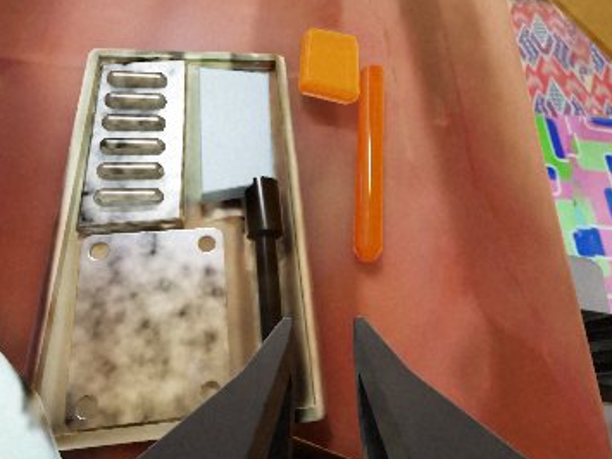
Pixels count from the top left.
How far back from the lens is the guitar bridge @ (147, 188)? Tell me briefly.
The depth is 14.9cm.
How far from the camera would you say the surface at (283, 132) is? Tell me briefly.
Roughly 17.5cm.
Tell me the distance between the camera and the metal neck plate @ (123, 299). Tell me briefly.
14.0cm or so.
